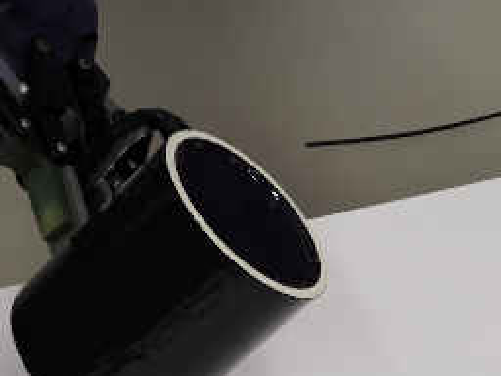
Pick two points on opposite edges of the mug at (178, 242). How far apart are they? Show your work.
True size: about 12.2 cm
Edges: (31, 375), (261, 168)
Apparent size = sqrt((261 - 31)^2 + (375 - 168)^2) = 309 px
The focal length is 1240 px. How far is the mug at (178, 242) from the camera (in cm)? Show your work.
Distance from the camera = focal length * true size / apparent size = 1240 * 12.2 / 309 = 49.0 cm
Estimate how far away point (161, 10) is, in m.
1.845
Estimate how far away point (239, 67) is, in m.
1.778
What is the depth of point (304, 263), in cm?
47.7
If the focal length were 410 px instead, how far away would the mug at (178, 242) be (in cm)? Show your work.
Distance from the camera = focal length * true size / apparent size = 410 * 12.2 / 309 = 16.2 cm
